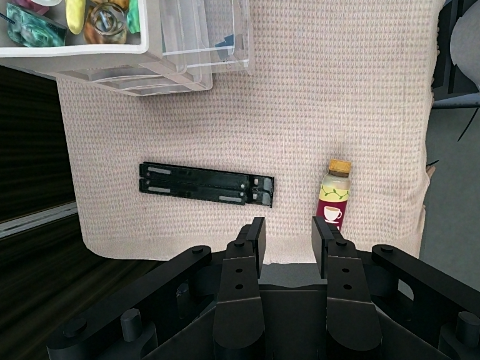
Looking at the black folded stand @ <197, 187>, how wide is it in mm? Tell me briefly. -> Looks like 65 mm.
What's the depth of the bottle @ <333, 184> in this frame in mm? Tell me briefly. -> 421 mm or so.
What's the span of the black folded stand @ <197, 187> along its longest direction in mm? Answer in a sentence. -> I make the black folded stand @ <197, 187> about 271 mm.
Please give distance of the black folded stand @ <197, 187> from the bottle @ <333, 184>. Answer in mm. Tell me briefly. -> ~266 mm
